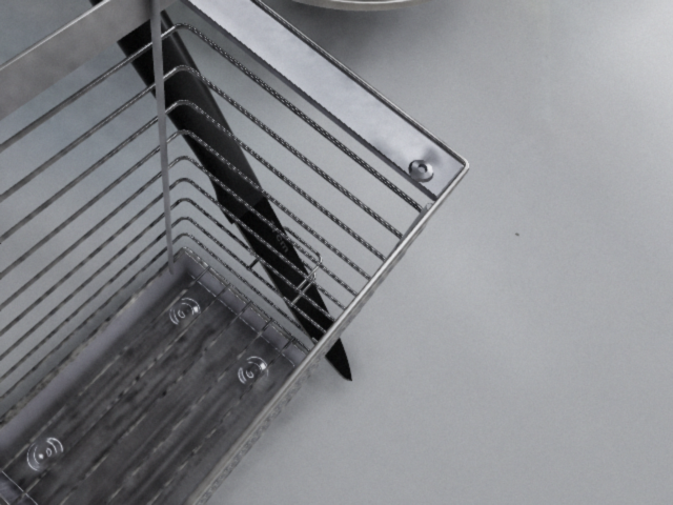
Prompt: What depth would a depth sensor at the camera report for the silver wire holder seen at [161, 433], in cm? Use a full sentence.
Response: In this image, the depth of the silver wire holder seen at [161, 433] is roughly 31.6cm.

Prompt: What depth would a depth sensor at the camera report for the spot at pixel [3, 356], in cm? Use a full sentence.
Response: In this image, the depth of the spot at pixel [3, 356] is roughly 24.3cm.

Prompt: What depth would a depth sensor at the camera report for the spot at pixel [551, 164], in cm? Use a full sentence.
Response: In this image, the depth of the spot at pixel [551, 164] is roughly 42.1cm.

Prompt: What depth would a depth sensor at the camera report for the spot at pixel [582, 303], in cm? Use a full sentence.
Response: In this image, the depth of the spot at pixel [582, 303] is roughly 38.7cm.

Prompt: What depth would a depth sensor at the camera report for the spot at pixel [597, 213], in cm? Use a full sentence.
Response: In this image, the depth of the spot at pixel [597, 213] is roughly 41.4cm.

